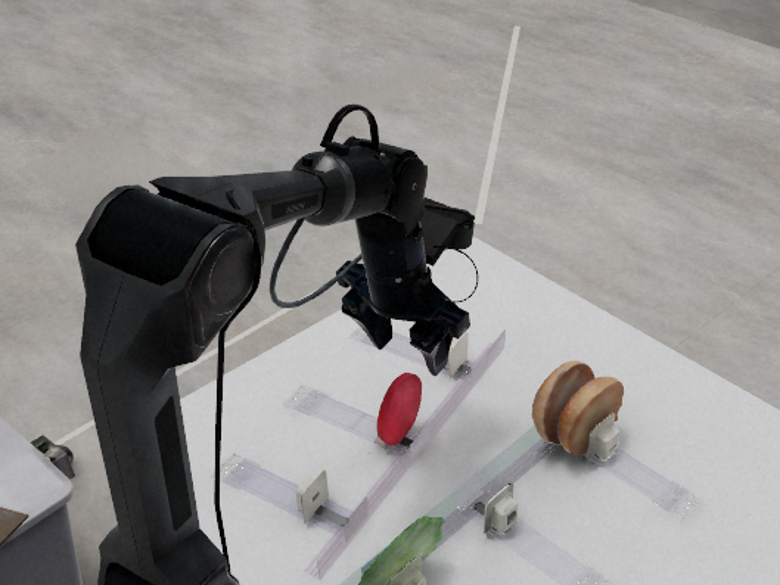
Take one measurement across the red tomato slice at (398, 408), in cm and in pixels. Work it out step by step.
Physical size ≈ 7.9 cm
Endpoints: (387, 443), (411, 373)
Size in the image = √((411 - 387)² + (443 - 373)²) = 74 px
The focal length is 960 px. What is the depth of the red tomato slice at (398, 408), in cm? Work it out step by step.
Depth = focal length · physical size / size in the image = 960 · 7.9 / 74 = 102.5 cm
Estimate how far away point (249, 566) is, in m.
0.936
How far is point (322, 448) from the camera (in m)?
1.055
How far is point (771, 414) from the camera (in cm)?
108.1
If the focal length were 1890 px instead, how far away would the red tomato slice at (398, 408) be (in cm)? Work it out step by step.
Depth = focal length · physical size / size in the image = 1890 · 7.9 / 74 = 201.8 cm
